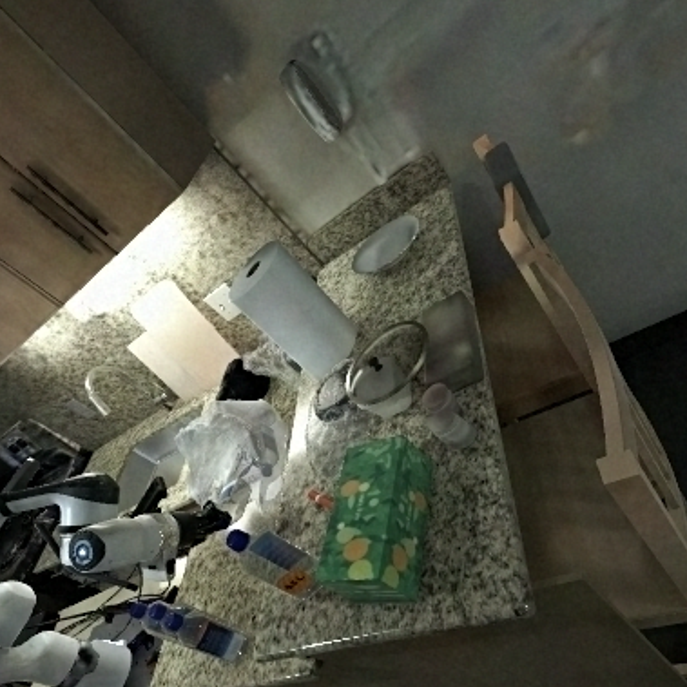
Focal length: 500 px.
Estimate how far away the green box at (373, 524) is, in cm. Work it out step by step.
Physical size ≈ 24.6 cm
Endpoints: (364, 603), (384, 438)
Size in pixels = √((384 − 364)² + (603 − 438)²) = 166 px
Distance = focal length × physical size ÷ size in pixels = 500 × 24.6 ÷ 166 = 74.1 cm
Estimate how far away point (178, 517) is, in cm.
100.1
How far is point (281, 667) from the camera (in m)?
0.929
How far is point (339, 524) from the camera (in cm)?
74.4
